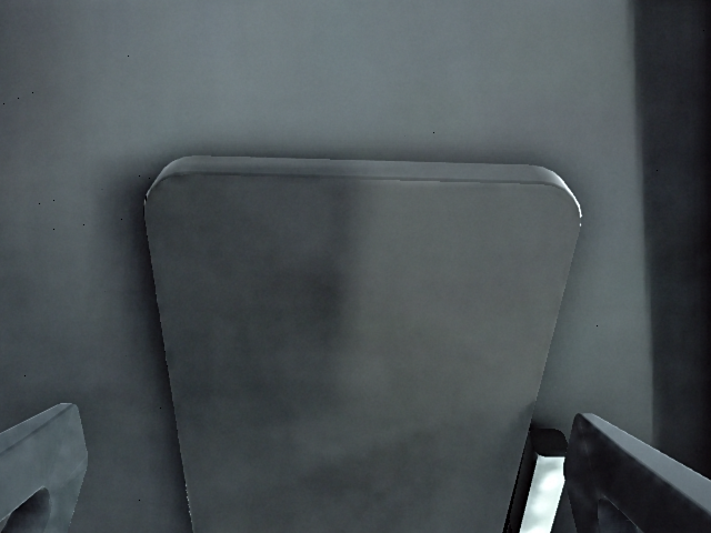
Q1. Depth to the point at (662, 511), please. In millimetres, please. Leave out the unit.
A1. 84

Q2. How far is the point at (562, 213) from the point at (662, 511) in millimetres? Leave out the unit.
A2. 48

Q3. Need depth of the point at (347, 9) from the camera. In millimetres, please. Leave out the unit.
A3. 99

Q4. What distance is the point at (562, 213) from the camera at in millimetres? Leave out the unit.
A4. 106

